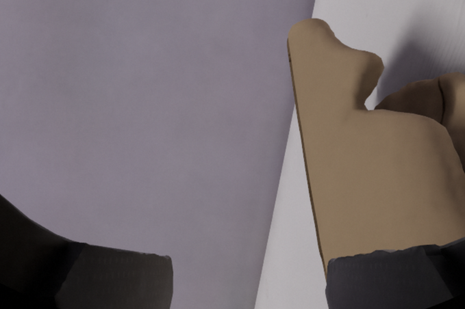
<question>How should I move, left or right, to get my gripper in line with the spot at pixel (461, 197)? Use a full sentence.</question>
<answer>Aligning the TCP with the spot at pixel (461, 197) requires a shift to the right.</answer>
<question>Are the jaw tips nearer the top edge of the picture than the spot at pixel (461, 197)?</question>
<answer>No.</answer>
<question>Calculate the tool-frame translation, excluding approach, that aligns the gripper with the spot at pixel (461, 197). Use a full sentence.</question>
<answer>The in-plane displacement from the gripper axis to the spot at pixel (461, 197) amounts to 94 millimetres right and 28 millimetres down.</answer>
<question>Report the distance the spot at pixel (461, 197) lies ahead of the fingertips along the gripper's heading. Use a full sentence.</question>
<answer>The approach depth from the fingertips to the spot at pixel (461, 197) is about 70 millimetres.</answer>
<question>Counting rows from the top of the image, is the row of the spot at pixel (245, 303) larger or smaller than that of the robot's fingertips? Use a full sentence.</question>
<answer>The row number is larger for the spot at pixel (245, 303).</answer>
